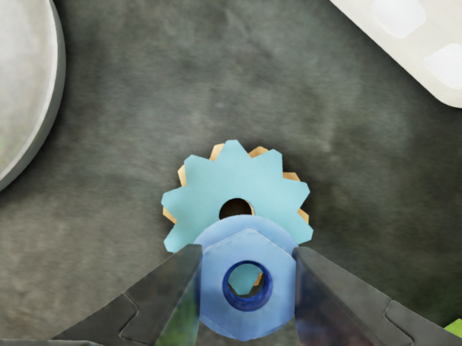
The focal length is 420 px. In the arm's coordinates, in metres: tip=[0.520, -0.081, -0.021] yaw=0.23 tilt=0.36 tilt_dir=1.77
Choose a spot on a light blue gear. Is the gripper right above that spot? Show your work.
Light blue gear: pixel (243, 173)
Going straight down, the gripper lands at: (235, 248)
Offset right in the picture ~ 0.002 m
Offset up in the picture ~ 0.025 m
Picture right, in the arm's axes = (cos(yaw), sin(yaw)) = (cos(0.23), sin(0.23)) = (0.974, 0.228)
Picture up, in the arm's axes = (-sin(yaw), cos(yaw)) = (-0.228, 0.974)
Move = offset right * picture right + offset up * picture up = 0.002 * (0.974, 0.228) + 0.025 * (-0.228, 0.974) = (-0.004, 0.025) m
New position = tip + move = (0.520, -0.081) + (-0.004, 0.025) = (0.516, -0.056) m
Distance to move = sqrt((-0.004)**2 + 0.025**2) = 0.025 m
Lined up (within 0.02 m)? 0.025 >= 0.02, so no
